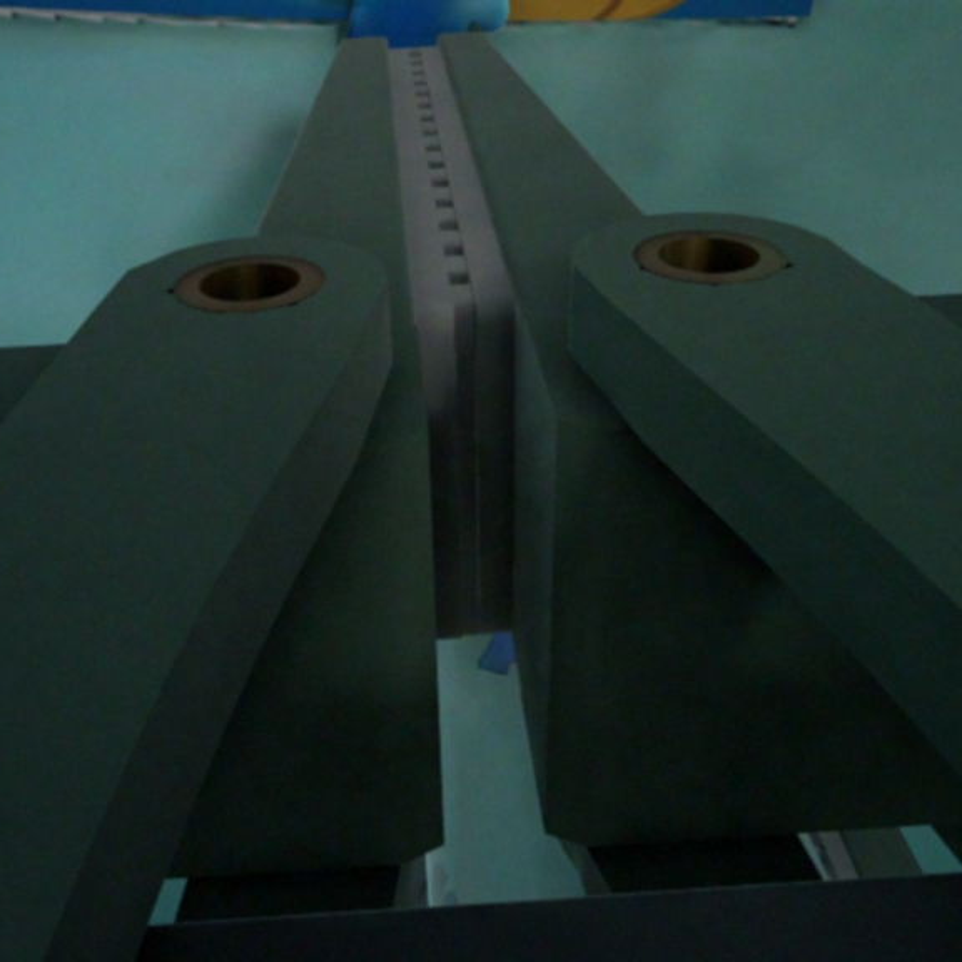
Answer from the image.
<question>In which lateral direction, left or right, does point (44, 222) sit relative to the gripper?</question>
<answer>left</answer>
